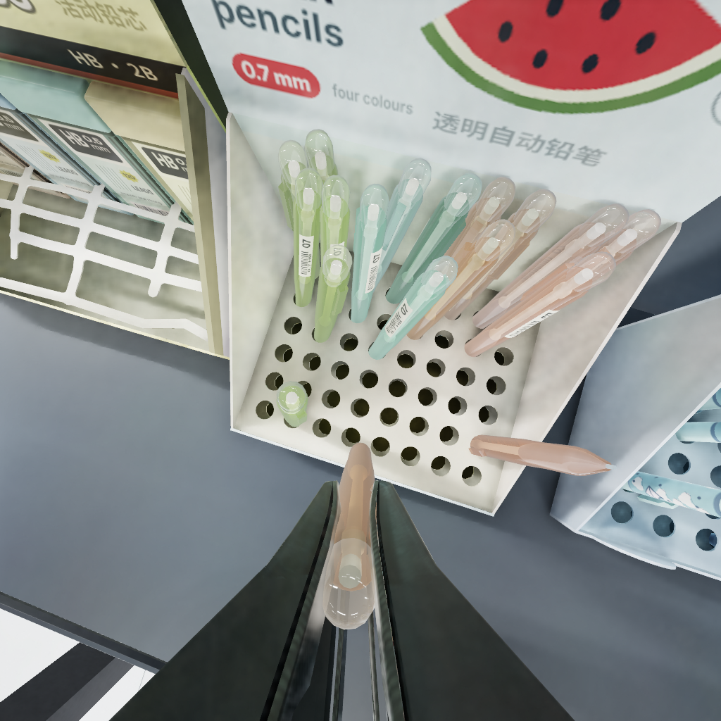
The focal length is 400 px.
So which is further, the turquoise pencil @ 370,258 or the point at 67,419? Answer: point at 67,419
the depth at the green pencil @ 308,242? Report lengths in centimeters. Leave out the unit. Answer: 16.8
7 centimeters: is the translucent pencil @ 551,288 farther than that from the camera? Answer: Yes
ok so the mechanical pencil @ 431,249 and the point at 371,38, which one is further away from the camera in this shot Answer: mechanical pencil @ 431,249
How far is the point at 251,439 from where the picture was taken? Report lengths in centimeters. Leave out the unit. Answer: 26.8
60 centimeters: is the point at 270,307 farther than that from the camera? Answer: No
How far does the camera sit from the point at 28,422? Report lengths in centimeters. Leave out the unit. Answer: 28.0
distance from the mechanical pencil @ 431,249 to the green pencil @ 308,242? Report lengths in centimeters. Leave out the unit. Answer: 5.2
